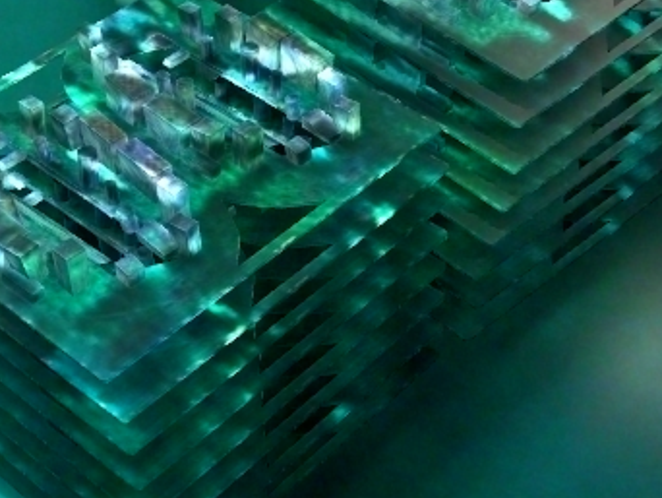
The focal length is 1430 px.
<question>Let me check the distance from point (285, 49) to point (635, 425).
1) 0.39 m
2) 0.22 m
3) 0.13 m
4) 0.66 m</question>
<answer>2</answer>
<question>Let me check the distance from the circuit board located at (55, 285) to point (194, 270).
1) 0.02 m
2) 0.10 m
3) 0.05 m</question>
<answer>3</answer>
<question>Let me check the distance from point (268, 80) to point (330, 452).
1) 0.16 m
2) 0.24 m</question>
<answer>1</answer>
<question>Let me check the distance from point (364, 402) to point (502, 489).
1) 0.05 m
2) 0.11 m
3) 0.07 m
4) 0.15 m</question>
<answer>3</answer>
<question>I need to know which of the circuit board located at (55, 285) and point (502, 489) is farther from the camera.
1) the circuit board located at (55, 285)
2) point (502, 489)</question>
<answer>2</answer>
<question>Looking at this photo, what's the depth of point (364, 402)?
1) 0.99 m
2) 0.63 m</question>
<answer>2</answer>
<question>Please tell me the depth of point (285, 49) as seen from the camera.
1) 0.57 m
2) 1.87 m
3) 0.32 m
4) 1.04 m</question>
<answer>1</answer>
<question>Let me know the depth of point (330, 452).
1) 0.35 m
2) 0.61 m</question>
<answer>2</answer>
